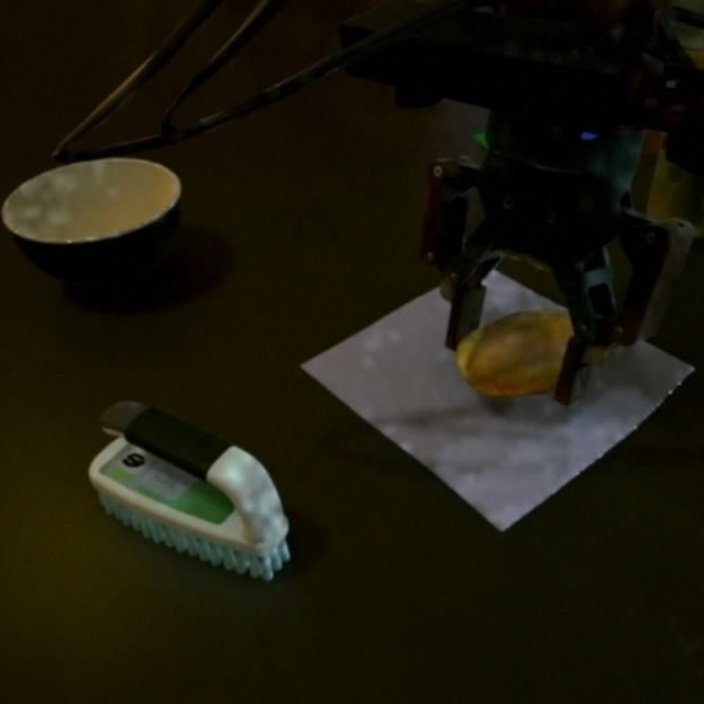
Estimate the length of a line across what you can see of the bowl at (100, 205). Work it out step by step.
Physical size ≈ 10.5 cm
Opposite edges: (6, 227), (179, 227)
Size in the image = 179 − 6 = 173 px
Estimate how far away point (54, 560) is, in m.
0.377
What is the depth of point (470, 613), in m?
0.348
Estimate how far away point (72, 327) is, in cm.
52.2
